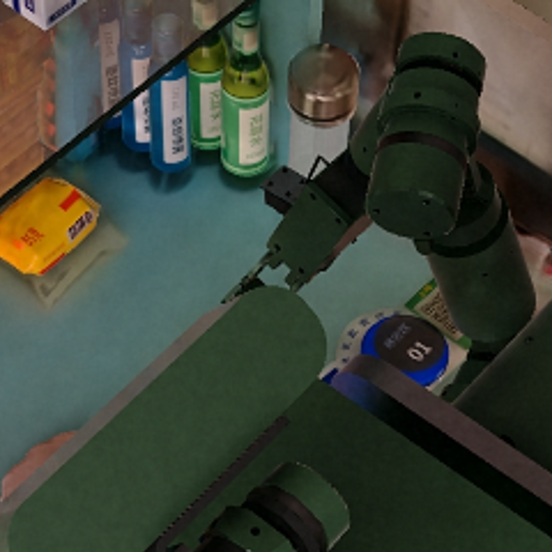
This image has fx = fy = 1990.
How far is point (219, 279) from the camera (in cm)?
185.9
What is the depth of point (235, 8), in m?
1.679
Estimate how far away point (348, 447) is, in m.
0.935
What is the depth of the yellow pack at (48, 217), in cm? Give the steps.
Real span: about 9.4 cm
Opposite edges: (7, 259), (77, 188)
Apparent span = sqrt((77 - 7)^2 + (259 - 188)^2) = 100 px
Distance = focal length * real span / apparent span = 1990 * 9.4 / 100 = 187.1 cm
